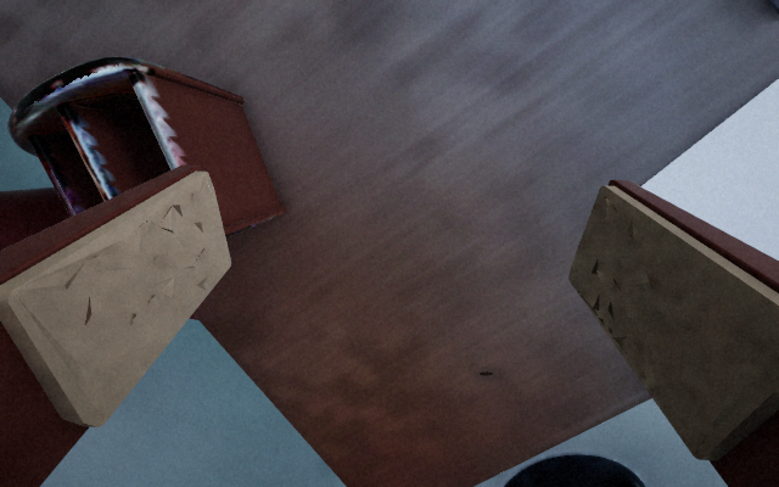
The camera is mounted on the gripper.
* **the surface at (76, 67) separation from fingertips:** 0.193 metres.
* **the surface at (78, 211) lateral side vs the fingertips:** Left.
* **the surface at (78, 211) forward separation from the fingertips along the gripper's pointing direction:** 0.127 metres.
* **TCP lateral offset to the surface at (195, 123):** 0.127 metres to the left.
